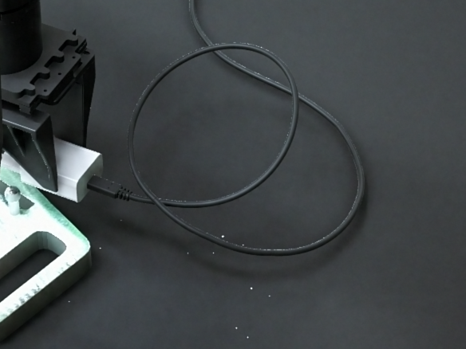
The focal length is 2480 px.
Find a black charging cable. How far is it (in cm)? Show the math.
Position in the image: (119, 190)
Endpoints: (200, 236), (291, 73)
Size in pixels = √((291 - 200)² + (236 - 73)²) = 187 px
Physical size ≈ 13.9 cm
Distance = focal length · physical size / size in pixels = 2480 · 13.9 / 187 = 184.3 cm
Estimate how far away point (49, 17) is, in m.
2.01
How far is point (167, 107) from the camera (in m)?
1.93
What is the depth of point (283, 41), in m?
1.98
